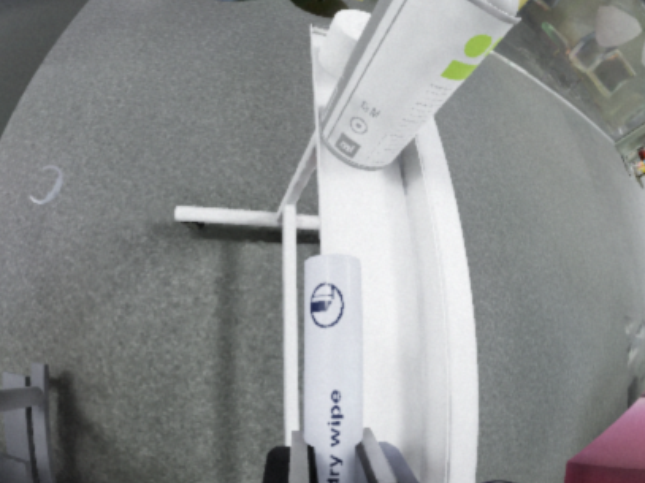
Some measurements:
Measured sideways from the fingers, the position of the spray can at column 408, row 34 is 4.0 cm right.
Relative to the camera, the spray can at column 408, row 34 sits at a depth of 11.9 cm.
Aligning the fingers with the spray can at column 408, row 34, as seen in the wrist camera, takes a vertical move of 17.4 cm up.
